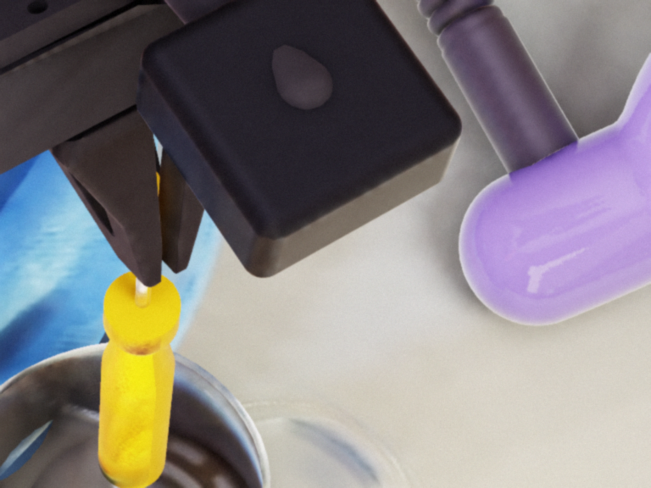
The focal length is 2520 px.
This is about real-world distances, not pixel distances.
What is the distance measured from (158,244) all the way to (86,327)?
194mm

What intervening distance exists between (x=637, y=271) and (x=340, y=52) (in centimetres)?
32.5

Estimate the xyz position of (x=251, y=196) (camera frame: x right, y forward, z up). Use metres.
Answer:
(-0.012, 0.416, 0.008)

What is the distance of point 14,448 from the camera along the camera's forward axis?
709 mm

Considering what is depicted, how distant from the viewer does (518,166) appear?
75.2 centimetres

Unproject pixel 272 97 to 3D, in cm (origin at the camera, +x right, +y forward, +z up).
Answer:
(-0.9, 42.3, 2.5)

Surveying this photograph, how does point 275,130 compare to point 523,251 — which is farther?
point 523,251

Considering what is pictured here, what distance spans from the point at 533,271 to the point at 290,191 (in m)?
0.33

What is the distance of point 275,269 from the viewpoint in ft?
1.41

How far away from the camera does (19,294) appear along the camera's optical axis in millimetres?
727

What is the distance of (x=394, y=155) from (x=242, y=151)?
1.01 inches

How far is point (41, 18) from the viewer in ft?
1.52

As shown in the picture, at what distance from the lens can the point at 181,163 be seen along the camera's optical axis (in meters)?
0.43

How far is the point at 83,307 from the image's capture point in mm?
730

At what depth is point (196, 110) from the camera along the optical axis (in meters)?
0.42

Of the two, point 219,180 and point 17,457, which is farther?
point 17,457
